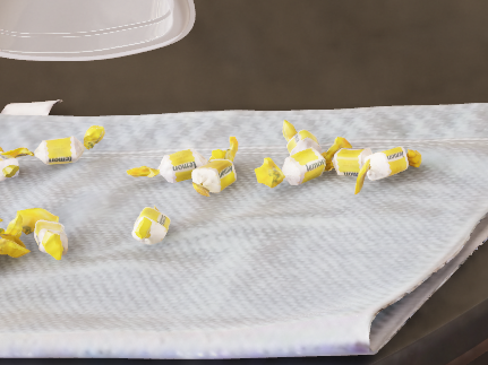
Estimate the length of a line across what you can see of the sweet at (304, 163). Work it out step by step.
Physical span ≈ 1.6 cm
Edges: (301, 151), (309, 180)
Span in the image = √((309 − 301)² + (180 − 151)²) = 30 px
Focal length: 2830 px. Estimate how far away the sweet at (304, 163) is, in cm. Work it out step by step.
Distance = focal length × physical span ÷ span in the image = 2830 × 1.6 ÷ 30 = 150.9 cm
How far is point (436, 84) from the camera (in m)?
1.610
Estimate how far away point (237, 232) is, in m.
1.380
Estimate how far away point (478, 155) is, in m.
1.435
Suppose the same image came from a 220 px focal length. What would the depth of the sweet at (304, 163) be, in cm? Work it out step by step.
Distance = focal length × physical span ÷ span in the image = 220 × 1.6 ÷ 30 = 11.7 cm
